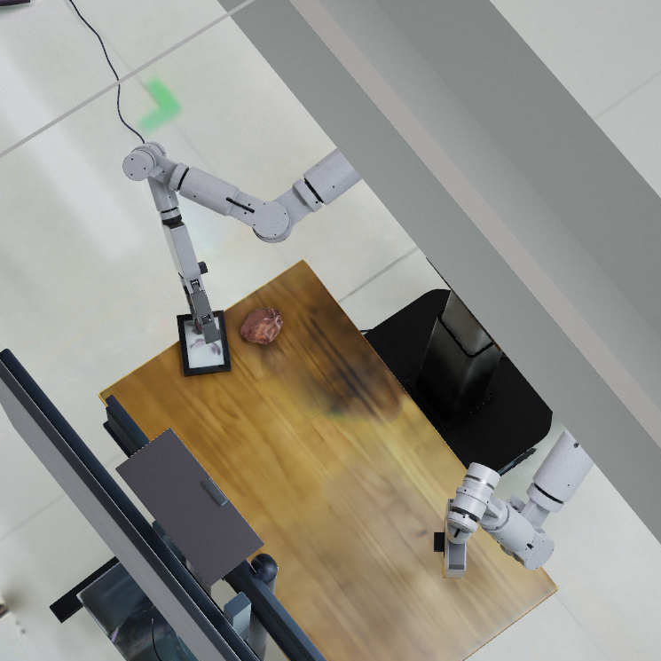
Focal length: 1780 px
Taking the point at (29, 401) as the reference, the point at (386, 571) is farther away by 0.93 m.
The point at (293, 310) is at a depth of 4.40 m.
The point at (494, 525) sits 3.64 m from the camera.
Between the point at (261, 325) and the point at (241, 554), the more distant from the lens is the point at (261, 325).
